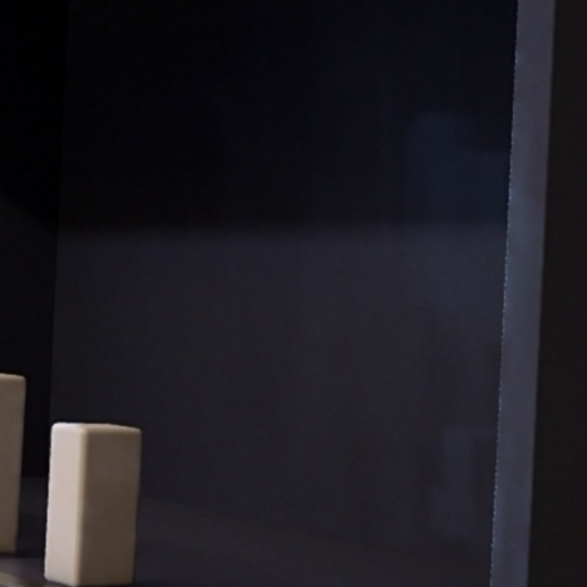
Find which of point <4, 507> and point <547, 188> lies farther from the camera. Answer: point <4, 507>
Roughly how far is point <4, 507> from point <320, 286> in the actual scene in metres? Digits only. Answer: 0.32
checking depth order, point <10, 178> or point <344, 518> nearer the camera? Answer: point <344, 518>
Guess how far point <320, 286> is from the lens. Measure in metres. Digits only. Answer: 1.36
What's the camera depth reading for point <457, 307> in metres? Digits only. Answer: 1.24
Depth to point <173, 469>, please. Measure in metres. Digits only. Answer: 1.51
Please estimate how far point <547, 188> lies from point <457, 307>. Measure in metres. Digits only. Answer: 0.58
